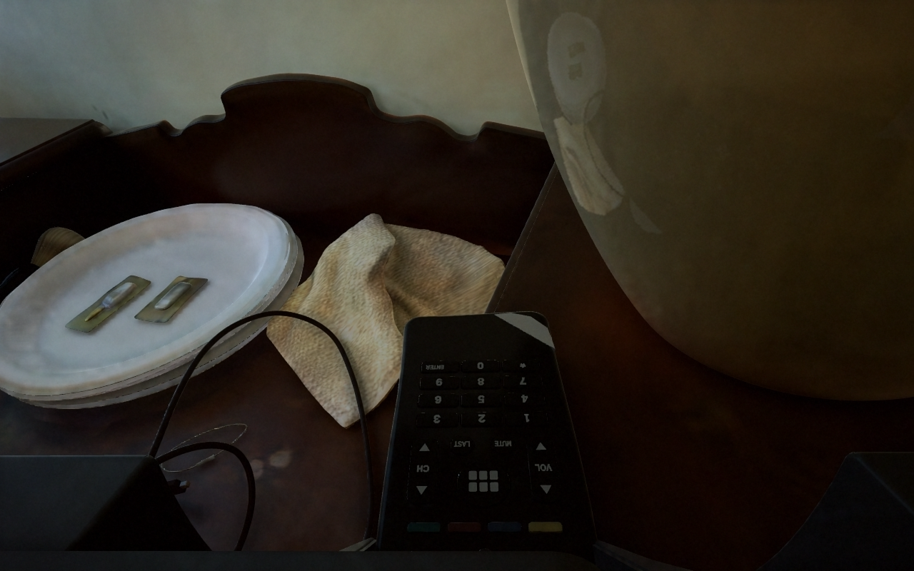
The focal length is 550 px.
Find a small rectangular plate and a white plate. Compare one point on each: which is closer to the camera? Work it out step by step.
Small rectangular plate: pixel (153, 309), depth ≈ 46.7 cm
White plate: pixel (143, 250), depth ≈ 55.7 cm
Compare the depths: 46.7 < 55.7
Answer: small rectangular plate
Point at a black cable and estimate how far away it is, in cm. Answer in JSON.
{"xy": [286, 313], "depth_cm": 39.3}
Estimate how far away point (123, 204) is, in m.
0.642
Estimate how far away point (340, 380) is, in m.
0.388
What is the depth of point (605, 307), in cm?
24.3
